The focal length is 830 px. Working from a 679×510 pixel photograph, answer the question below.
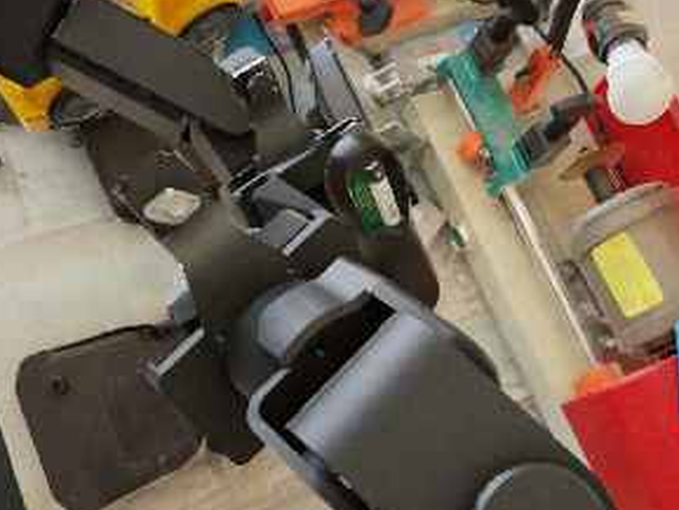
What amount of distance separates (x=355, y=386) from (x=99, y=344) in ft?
1.525

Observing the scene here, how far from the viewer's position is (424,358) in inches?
11.03

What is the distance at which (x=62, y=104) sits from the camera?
0.745 meters

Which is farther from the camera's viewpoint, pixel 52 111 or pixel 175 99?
pixel 52 111

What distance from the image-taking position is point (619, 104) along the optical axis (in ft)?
2.004

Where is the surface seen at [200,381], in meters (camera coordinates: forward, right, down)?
(0.346, -0.056, 0.052)

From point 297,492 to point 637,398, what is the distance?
29.8 centimetres

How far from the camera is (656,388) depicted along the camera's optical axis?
63.1 centimetres

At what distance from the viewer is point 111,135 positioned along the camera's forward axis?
2.555 ft

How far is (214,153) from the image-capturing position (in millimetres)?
610

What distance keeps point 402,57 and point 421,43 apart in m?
0.029

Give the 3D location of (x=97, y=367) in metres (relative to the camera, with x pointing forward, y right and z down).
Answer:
(0.695, -0.194, 0.091)

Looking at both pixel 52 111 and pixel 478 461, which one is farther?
pixel 52 111

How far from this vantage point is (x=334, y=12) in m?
0.821

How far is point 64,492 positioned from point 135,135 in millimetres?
318

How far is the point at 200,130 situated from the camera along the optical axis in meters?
0.603
